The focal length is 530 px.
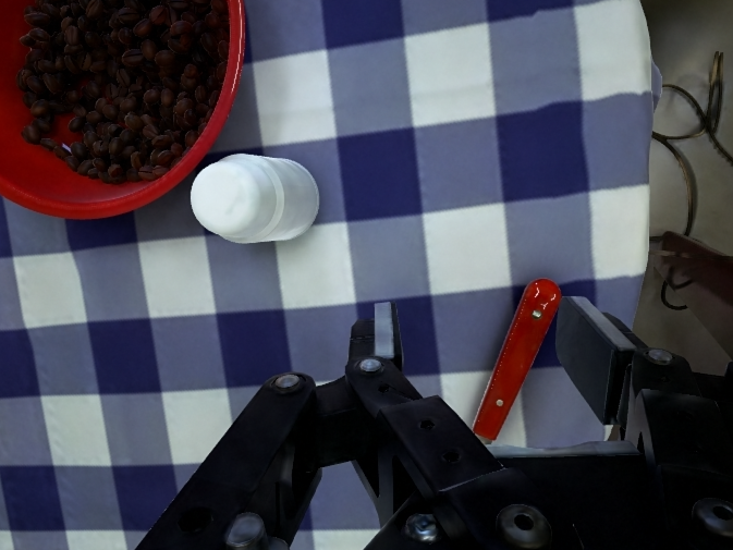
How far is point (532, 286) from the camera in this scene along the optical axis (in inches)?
10.09

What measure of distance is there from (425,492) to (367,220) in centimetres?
20.5

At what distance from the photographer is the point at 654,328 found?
0.962 m

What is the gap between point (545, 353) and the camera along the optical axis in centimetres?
27.0

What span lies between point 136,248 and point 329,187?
11.8cm

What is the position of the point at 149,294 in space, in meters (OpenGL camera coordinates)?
(-0.124, -0.011, -0.306)

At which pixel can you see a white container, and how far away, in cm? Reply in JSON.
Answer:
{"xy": [253, 193], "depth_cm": 21.3}

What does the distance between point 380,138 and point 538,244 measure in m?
0.096

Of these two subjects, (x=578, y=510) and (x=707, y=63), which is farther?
(x=707, y=63)

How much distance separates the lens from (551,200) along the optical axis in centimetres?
26.0

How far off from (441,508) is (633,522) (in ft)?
0.096

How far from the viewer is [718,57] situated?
2.871 ft

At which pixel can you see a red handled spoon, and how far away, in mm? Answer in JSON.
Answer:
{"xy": [527, 316], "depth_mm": 257}

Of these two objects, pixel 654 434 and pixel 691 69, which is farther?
pixel 691 69

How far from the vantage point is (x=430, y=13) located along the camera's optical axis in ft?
0.846

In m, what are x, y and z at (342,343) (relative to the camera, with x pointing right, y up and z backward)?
(-0.013, -0.037, -0.289)

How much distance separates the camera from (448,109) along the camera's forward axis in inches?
10.33

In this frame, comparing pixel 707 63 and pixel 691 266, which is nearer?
pixel 691 266

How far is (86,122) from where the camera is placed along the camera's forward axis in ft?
0.947
